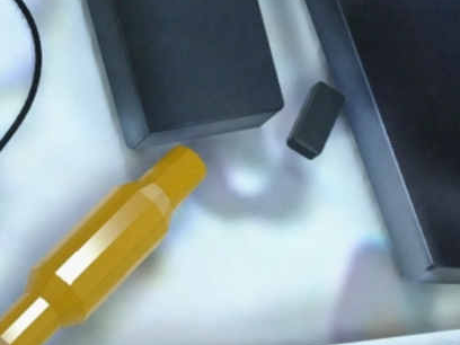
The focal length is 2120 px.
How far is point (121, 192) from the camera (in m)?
1.04
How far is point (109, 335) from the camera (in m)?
1.05
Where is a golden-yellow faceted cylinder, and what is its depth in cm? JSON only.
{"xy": [115, 240], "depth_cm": 102.3}
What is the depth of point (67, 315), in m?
1.01
